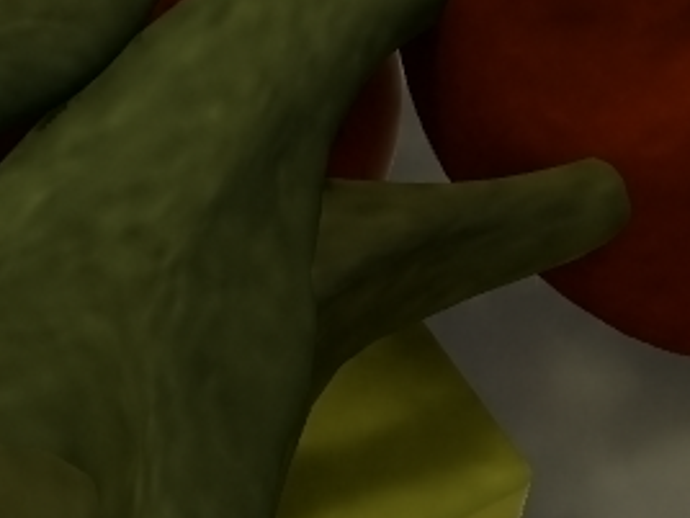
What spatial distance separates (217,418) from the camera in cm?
20.3

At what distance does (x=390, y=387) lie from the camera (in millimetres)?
255

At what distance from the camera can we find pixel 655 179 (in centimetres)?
23.6

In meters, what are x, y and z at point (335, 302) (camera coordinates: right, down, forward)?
(-0.001, 0.004, 0.225)

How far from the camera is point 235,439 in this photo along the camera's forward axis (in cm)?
20.4

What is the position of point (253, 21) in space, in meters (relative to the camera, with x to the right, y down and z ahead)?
(-0.008, -0.020, 0.235)

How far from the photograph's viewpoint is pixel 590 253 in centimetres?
24.3

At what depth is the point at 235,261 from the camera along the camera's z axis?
0.215 meters

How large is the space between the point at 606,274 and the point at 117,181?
0.047 meters

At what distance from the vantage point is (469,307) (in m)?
0.288

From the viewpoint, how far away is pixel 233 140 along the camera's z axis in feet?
0.730

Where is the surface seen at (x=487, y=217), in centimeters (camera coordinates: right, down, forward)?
(1.2, -0.3, 23.3)

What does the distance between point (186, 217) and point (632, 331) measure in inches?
2.28

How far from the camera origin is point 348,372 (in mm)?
256
